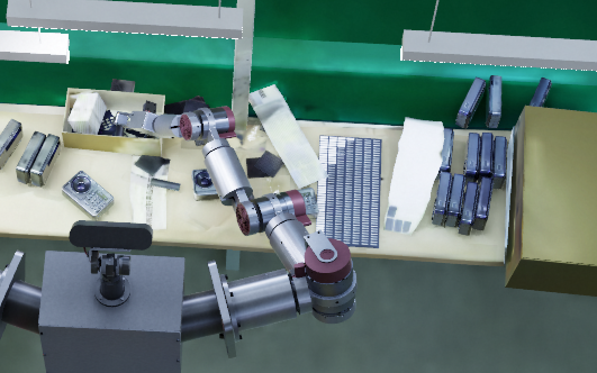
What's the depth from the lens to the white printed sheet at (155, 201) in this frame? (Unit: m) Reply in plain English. The camera sees the white printed sheet at (155, 201) at a depth of 4.36 meters.
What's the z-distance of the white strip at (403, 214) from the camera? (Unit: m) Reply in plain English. From the lens, the white strip at (403, 214) is about 4.36 meters away.
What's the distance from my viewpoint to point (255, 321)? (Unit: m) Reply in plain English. Relative to the camera, point (255, 321) sits at a depth of 3.74 meters.
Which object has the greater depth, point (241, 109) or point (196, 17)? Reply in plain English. Of point (241, 109) and point (196, 17), the more remote from the camera is point (241, 109).
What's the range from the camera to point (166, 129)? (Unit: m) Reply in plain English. The distance between the camera and point (166, 129) comes out to 4.14 meters.
